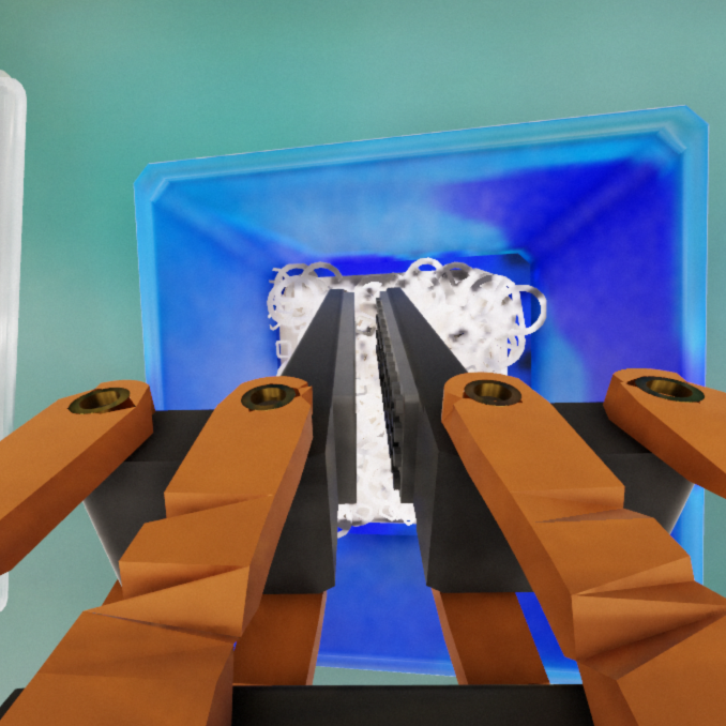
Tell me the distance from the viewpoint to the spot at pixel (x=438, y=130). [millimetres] 136 mm.
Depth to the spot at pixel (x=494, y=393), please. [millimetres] 44 mm.
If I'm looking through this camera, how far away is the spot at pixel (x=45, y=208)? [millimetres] 151 mm.
